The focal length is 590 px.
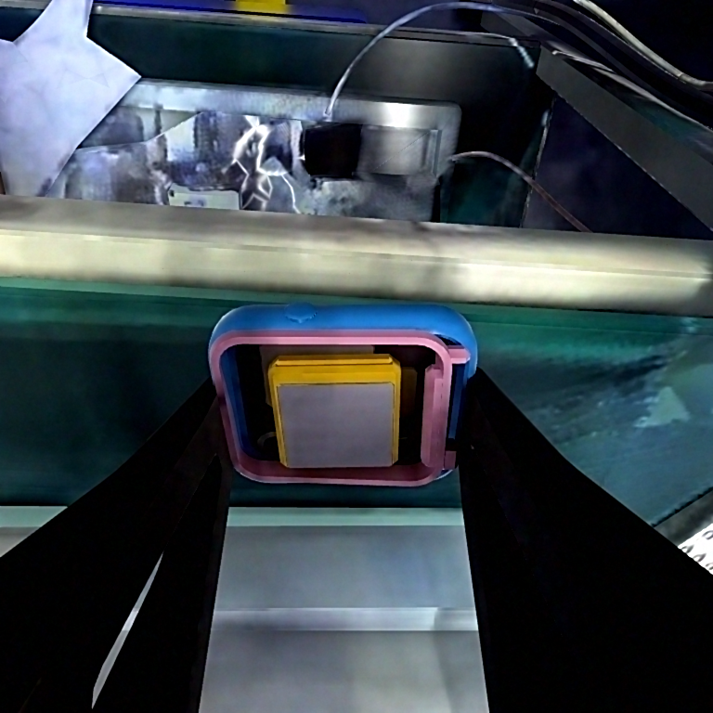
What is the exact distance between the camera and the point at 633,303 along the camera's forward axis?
0.162m

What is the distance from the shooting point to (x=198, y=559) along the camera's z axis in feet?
0.321

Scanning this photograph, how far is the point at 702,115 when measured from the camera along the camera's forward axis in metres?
0.098

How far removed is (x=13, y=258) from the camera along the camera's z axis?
154 millimetres

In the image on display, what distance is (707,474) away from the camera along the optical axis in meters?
0.191

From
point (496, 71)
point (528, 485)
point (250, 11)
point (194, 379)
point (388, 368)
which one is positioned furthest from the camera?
point (250, 11)

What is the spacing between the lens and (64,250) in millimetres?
153

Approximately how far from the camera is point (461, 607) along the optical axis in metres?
0.148

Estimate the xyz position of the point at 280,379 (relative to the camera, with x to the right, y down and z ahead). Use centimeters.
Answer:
(-1.3, 0.4, 9.9)

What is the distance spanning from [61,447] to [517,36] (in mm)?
473

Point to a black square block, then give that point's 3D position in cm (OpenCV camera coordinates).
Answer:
(332, 143), at (-2.0, -18.3, 50.3)

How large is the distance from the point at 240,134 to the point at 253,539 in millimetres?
409

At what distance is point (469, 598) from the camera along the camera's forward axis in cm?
15.0

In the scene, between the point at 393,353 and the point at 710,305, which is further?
the point at 710,305

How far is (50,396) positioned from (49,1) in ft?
1.437

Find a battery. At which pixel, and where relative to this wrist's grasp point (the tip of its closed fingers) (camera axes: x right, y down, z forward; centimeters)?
[348,407], offset (0.1, 0.2, -1.0)

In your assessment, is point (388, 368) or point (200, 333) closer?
point (388, 368)

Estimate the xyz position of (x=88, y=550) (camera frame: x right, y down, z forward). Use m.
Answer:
(-0.029, 0.021, 0.064)

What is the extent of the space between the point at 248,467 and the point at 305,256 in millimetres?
63
